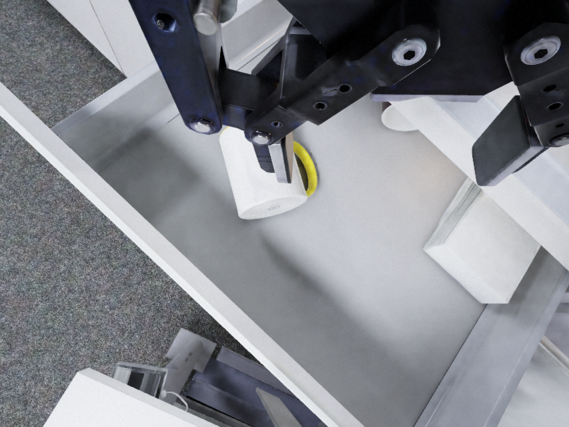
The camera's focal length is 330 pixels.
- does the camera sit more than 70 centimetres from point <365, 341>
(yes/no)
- no
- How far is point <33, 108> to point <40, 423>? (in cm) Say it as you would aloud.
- ninety-three centimetres
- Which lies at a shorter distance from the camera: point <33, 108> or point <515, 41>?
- point <515, 41>
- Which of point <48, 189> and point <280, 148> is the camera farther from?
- point <48, 189>
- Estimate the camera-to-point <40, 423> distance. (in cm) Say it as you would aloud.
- ninety-one centimetres
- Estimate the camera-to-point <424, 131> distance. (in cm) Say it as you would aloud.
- thirty-eight centimetres
